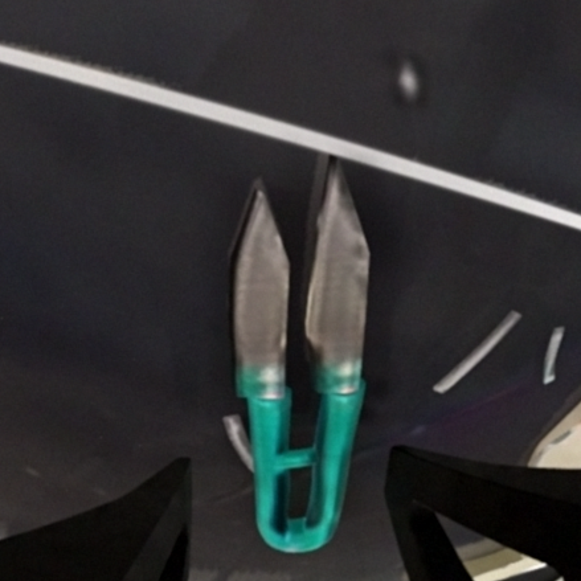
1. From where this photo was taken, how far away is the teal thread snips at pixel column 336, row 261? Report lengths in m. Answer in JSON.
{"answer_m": 0.077}
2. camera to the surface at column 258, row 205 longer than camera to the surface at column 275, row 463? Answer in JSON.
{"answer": false}
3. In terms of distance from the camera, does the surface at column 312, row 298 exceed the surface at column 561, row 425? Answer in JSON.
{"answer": false}
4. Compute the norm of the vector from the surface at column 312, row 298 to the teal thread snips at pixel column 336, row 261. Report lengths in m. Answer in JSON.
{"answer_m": 0.008}
